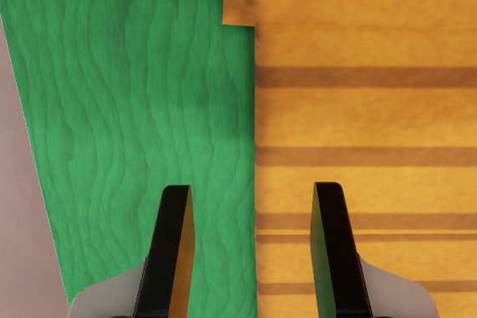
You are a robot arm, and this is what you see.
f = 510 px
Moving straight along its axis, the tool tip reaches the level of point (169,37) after 3 cm.
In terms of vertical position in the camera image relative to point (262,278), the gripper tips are further up.
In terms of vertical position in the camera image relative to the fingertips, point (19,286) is further down.
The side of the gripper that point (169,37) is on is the left.
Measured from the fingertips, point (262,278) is 6 cm away.
